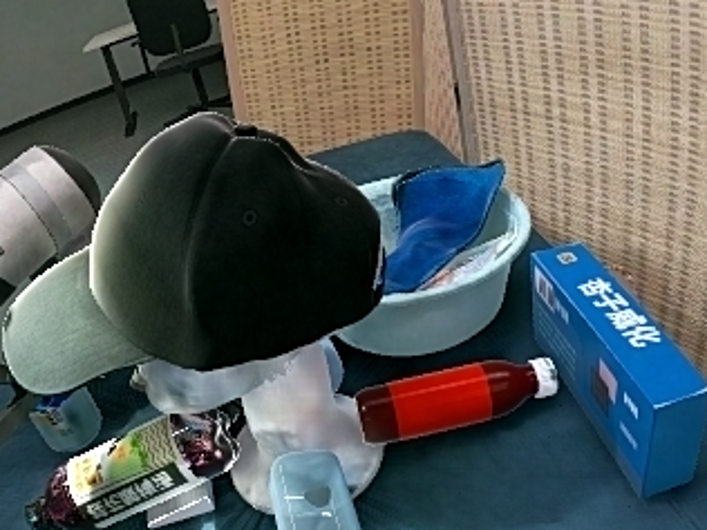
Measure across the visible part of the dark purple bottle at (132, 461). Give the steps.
True span ~ 6.1 cm
Opposite edges: (121, 436), (152, 504)
Span in the image = sqrt((152 - 121)**2 + (504 - 436)**2) = 75 px
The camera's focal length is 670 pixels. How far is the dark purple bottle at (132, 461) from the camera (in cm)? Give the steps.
Distance = focal length * true span / span in the image = 670 * 6.1 / 75 = 54.5 cm
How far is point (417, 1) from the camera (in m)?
1.315
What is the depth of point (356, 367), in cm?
64.9
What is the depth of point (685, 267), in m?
0.780
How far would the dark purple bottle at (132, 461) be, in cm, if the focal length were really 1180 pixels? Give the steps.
Distance = focal length * true span / span in the image = 1180 * 6.1 / 75 = 96.0 cm
